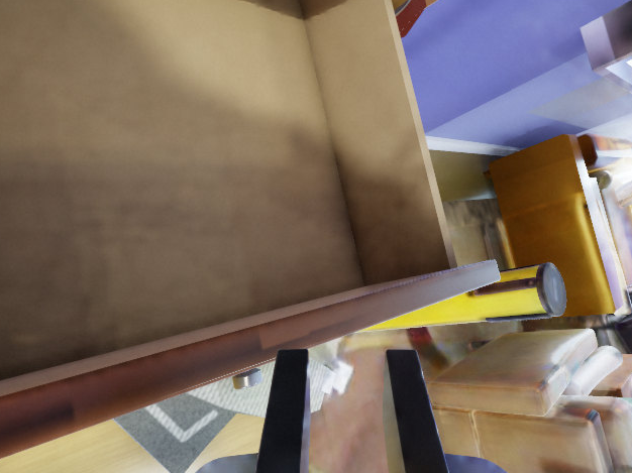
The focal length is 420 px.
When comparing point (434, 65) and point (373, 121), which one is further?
point (434, 65)

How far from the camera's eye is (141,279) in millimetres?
248

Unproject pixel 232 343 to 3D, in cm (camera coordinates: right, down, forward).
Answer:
(-3.0, 3.9, 15.5)

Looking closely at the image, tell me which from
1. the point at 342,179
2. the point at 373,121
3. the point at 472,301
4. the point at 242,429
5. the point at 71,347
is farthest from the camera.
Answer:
the point at 242,429

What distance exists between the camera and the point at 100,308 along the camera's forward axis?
0.758ft

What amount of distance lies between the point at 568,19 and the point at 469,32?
0.334 metres

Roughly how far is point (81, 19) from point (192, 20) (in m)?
0.077

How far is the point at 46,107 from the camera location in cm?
23.8

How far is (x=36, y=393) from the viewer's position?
0.117 m

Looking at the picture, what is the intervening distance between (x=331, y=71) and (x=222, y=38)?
0.095 metres

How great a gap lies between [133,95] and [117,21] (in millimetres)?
49

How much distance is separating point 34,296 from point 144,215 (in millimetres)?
71

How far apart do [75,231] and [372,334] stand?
156.9 centimetres

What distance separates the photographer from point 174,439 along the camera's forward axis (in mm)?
1138

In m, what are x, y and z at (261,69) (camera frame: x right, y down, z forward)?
(-0.043, -0.134, 0.345)

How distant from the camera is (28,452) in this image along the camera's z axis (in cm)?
96.6

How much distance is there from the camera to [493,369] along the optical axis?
1.557 m

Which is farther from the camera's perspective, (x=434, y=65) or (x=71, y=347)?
(x=434, y=65)

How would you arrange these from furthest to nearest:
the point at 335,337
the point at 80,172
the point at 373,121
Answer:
1. the point at 373,121
2. the point at 80,172
3. the point at 335,337

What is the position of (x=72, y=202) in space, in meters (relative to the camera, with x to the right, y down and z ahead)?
(-0.132, -0.018, 0.235)

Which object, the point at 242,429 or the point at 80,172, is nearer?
the point at 80,172

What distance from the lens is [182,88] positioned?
0.295m

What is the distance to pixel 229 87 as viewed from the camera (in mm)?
320
